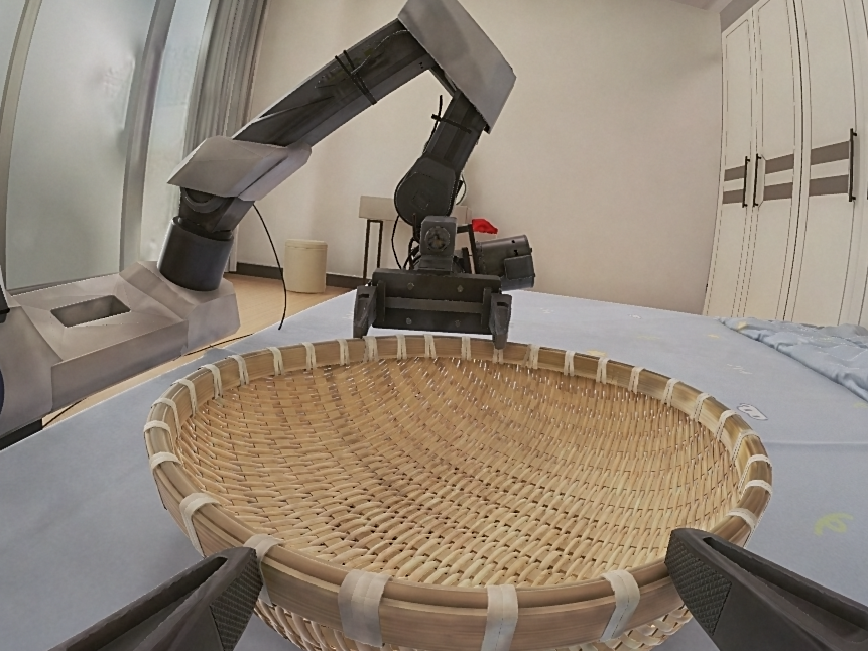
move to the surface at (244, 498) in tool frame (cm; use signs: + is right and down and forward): (-10, 4, 11)
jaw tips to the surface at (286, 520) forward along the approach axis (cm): 11
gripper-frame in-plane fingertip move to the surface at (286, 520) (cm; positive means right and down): (-8, 5)
